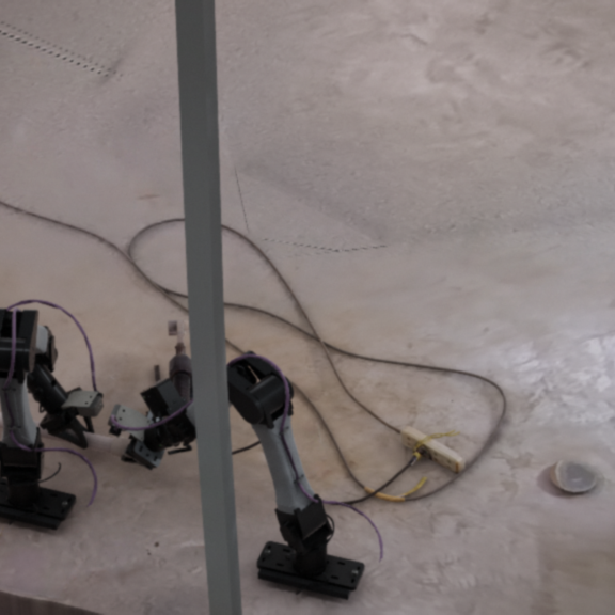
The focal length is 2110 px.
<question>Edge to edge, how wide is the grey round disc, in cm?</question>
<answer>approximately 9 cm</answer>
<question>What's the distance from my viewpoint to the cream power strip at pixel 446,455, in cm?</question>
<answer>approximately 427 cm</answer>
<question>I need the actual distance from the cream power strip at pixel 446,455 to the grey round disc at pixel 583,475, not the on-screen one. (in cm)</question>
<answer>approximately 28 cm</answer>
